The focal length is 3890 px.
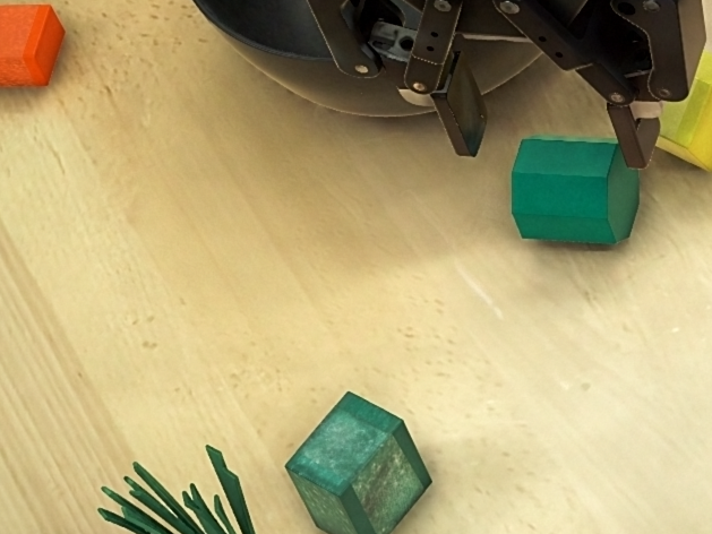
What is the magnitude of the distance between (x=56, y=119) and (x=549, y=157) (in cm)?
23.3

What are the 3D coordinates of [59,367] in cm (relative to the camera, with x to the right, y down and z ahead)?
(-11.2, 3.8, 146.7)

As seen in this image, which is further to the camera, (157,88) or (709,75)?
(157,88)

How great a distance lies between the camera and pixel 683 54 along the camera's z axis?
130.7 cm

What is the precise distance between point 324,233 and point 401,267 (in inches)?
1.49

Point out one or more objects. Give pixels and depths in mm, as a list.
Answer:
- red block (32, 33): 1551 mm
- green block (583, 169): 1404 mm

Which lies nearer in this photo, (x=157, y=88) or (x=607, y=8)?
(x=607, y=8)

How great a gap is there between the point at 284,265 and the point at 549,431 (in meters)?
0.14

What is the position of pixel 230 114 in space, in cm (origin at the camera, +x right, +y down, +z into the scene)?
(-4.9, -6.0, 152.1)

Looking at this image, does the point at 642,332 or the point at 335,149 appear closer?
the point at 642,332

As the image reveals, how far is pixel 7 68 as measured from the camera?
1.55m

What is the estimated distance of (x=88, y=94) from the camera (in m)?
1.55

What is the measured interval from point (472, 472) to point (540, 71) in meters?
0.18

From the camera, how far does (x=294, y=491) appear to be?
1.40 m

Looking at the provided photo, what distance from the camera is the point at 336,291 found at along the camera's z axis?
57.15 inches

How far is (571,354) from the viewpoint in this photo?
1.40 meters

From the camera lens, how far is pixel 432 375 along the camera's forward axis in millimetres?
1415

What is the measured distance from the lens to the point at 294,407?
142.4 cm
